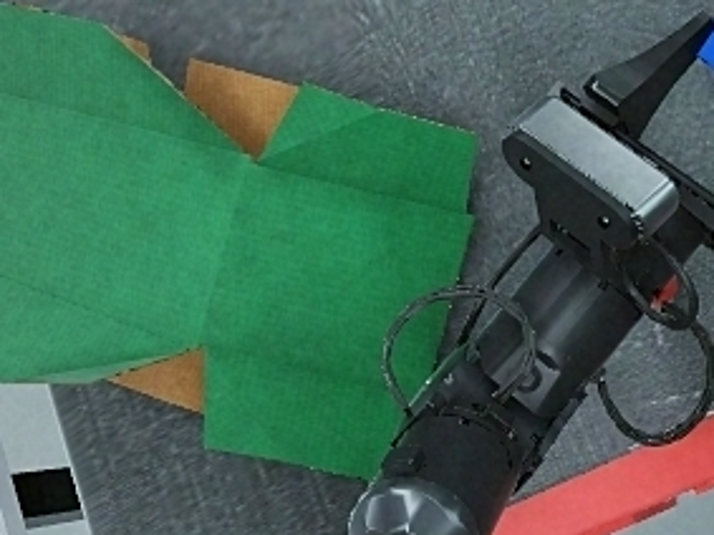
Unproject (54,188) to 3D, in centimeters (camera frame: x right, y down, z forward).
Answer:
(-18.5, -5.1, 78.4)

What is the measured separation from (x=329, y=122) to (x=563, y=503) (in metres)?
0.262

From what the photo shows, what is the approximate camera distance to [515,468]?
541mm

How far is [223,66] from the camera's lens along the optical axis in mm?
809

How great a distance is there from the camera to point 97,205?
76.6cm

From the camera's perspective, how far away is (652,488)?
2.204ft

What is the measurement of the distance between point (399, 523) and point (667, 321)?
0.155 meters

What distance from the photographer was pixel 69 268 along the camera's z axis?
0.773 m

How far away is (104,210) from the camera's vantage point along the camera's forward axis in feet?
2.501

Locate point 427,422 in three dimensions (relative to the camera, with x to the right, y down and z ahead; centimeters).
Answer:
(3.2, 6.9, 53.9)

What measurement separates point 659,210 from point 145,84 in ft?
1.207

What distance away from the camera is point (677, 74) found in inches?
23.61

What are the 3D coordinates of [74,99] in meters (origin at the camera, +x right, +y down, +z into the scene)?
(-0.173, -0.106, 0.778)

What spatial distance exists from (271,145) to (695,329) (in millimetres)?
271

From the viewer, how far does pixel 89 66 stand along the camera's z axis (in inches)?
30.07

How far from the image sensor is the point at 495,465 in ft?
1.718
